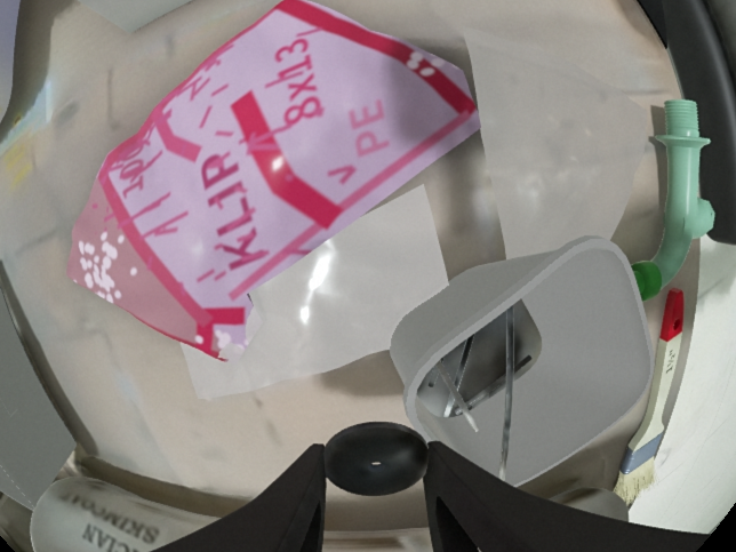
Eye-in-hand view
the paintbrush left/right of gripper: right
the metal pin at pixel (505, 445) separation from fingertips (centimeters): 6.3
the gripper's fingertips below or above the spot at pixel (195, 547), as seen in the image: above
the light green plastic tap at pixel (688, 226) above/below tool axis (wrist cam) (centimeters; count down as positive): -6.0
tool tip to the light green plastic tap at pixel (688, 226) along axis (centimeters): 3.5
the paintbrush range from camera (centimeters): 13.0
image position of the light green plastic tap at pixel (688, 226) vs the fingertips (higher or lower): higher
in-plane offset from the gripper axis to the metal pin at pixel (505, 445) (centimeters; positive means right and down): (5.2, 2.4)
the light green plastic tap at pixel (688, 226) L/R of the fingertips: right
